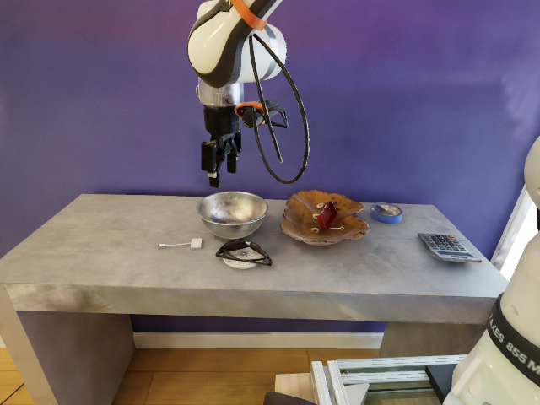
Along the viewing direction, how far away is the silver metal bowl at pixel (232, 217)?
37.3 inches
Report the depth value at the red toy wagon at pixel (324, 221).
35.3 inches
Which is the far one, the blue tape roll at pixel (384, 219) or the black sunglasses at pixel (235, 245)?
The blue tape roll
How far is the grey calculator at pixel (453, 245) from me, looking through this camera?
32.9 inches
For this image, determine the depth of the point at (436, 203).
44.2 inches
Which is farther from the spot the photo was taken from, the point at (333, 94) or the point at (216, 183)?
The point at (333, 94)
From the camera, how far is the point at (278, 348)?
56.4 inches
